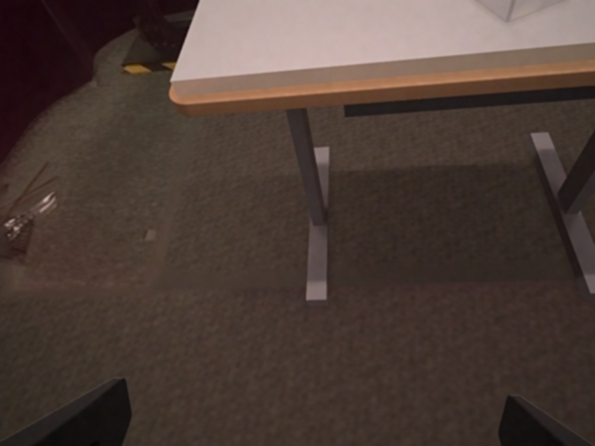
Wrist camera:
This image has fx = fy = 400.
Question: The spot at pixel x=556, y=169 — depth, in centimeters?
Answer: 109.3 centimeters

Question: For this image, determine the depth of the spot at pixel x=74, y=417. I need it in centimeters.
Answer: 8.7 centimeters

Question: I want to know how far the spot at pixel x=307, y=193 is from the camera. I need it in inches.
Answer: 39.5 inches

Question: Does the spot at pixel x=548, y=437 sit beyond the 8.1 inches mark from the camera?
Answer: no

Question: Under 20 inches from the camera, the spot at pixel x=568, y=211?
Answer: no

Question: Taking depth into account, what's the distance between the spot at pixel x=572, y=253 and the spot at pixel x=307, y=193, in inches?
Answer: 26.5 inches

